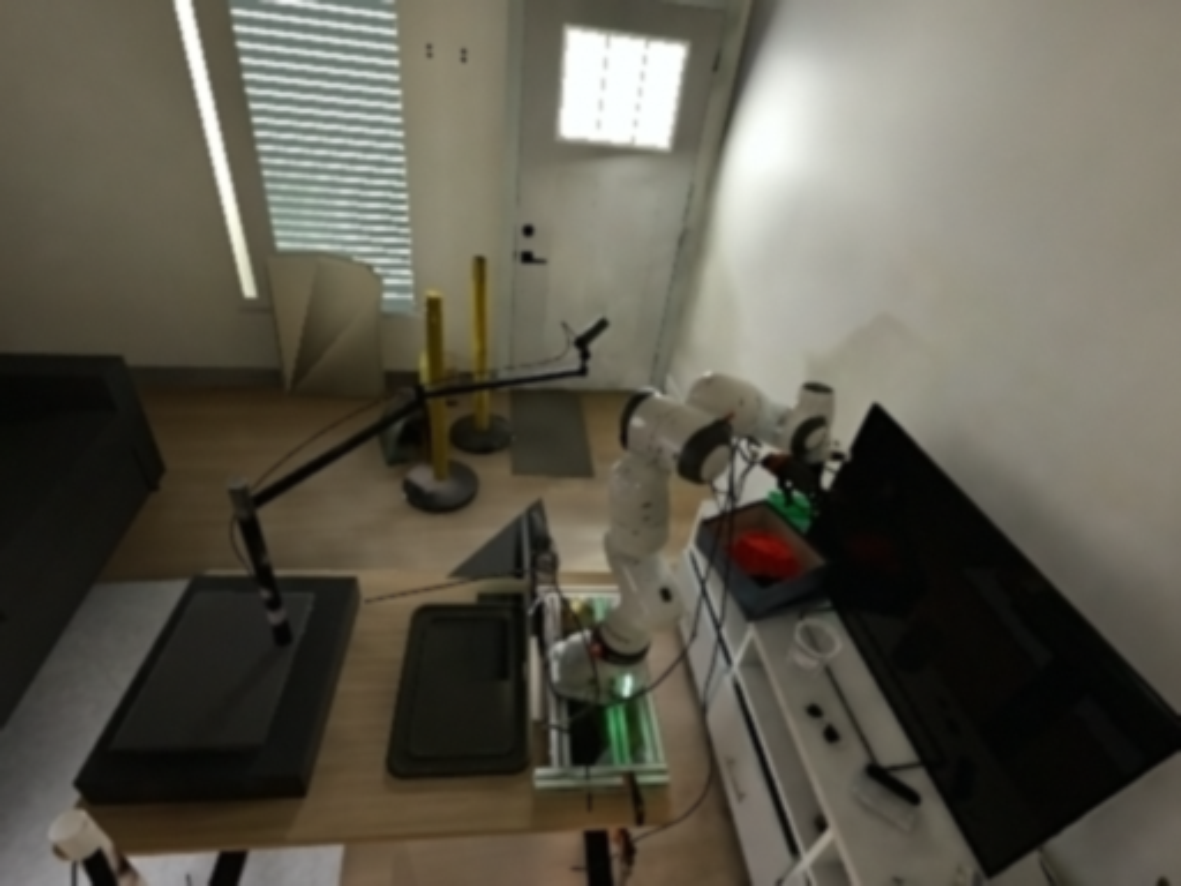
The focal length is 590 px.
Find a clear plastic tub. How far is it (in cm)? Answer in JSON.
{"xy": [824, 642], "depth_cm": 161.7}
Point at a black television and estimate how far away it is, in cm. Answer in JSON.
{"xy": [1043, 684], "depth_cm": 113.7}
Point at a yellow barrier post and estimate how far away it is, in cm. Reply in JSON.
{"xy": [448, 487], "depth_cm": 286.1}
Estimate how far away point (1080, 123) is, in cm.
127.2
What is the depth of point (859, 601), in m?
1.670
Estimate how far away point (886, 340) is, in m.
1.863
